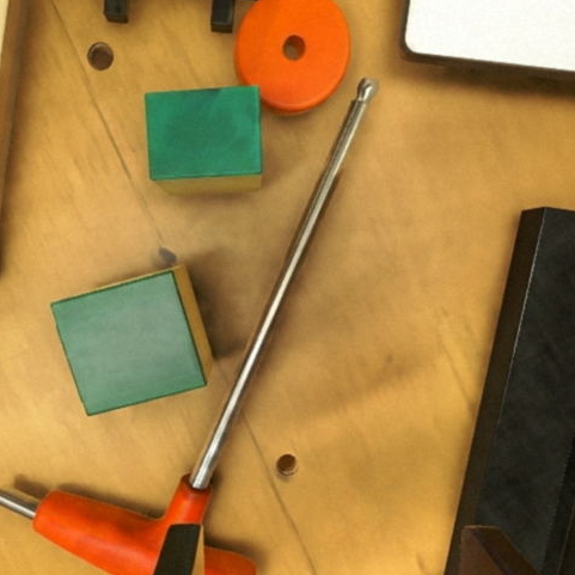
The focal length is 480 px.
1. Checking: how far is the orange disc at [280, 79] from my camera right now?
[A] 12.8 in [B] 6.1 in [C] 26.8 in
B
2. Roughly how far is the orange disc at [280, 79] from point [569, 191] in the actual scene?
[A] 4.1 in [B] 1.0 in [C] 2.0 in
A
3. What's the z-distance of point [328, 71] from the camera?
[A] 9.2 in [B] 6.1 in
B
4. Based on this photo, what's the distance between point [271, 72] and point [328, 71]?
0.7 in.
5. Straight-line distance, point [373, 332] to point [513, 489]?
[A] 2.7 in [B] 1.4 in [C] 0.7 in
A
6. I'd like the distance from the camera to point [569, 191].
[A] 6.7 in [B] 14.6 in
A
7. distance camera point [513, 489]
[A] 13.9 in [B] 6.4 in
B
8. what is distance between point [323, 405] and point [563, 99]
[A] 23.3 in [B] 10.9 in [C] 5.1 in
C
